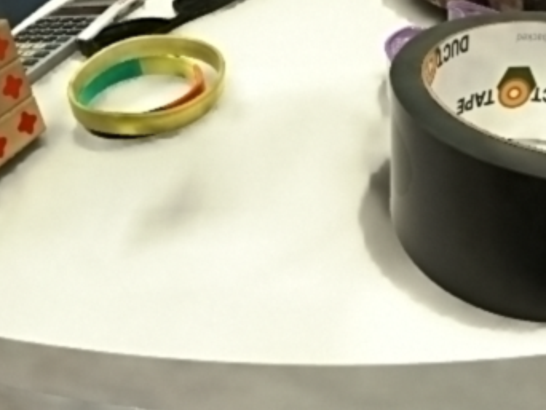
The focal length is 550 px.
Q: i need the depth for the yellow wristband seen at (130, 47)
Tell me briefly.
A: Depth: 25.0 cm.
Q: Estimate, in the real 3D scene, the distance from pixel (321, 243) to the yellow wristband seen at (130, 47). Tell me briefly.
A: The distance is about 14.7 cm.
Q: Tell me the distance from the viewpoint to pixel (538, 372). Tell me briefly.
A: 12.8 cm, roughly.
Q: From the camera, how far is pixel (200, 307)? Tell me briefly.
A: Around 15.4 cm.
